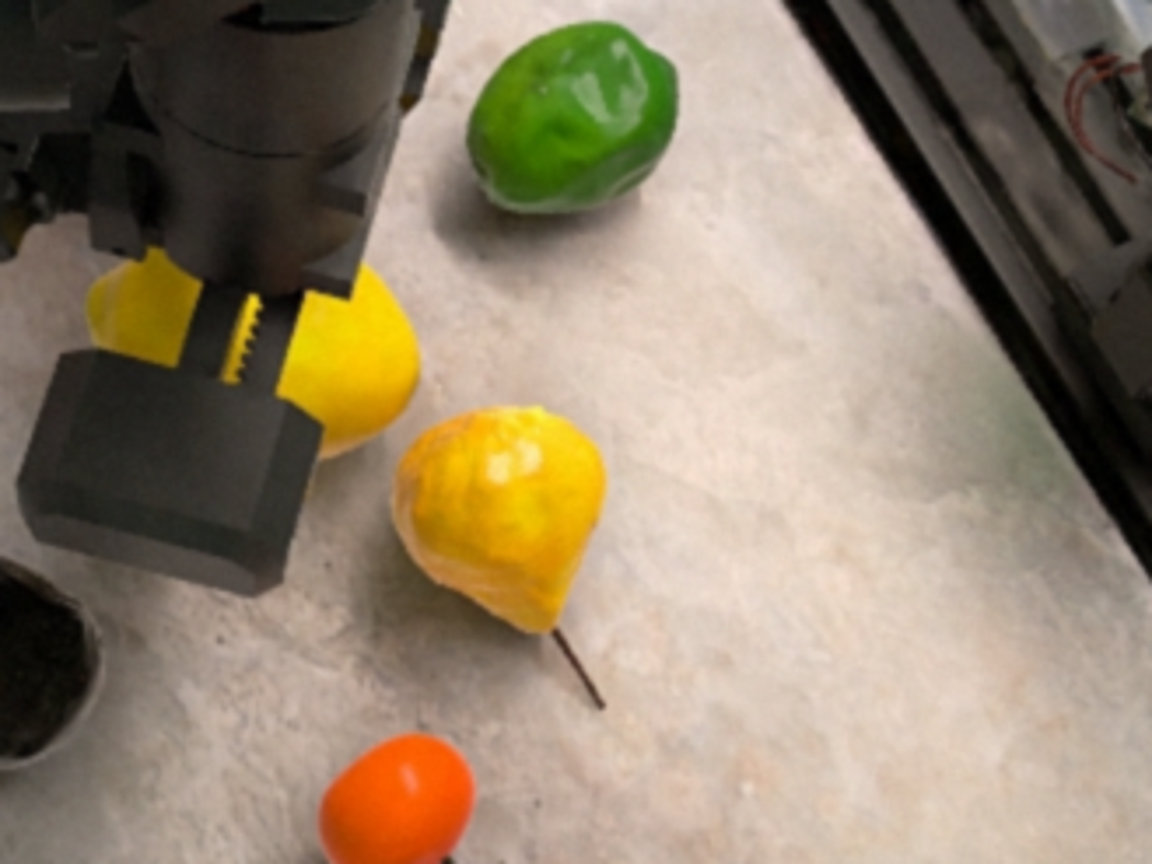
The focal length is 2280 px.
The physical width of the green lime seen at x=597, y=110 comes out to 0.061m.
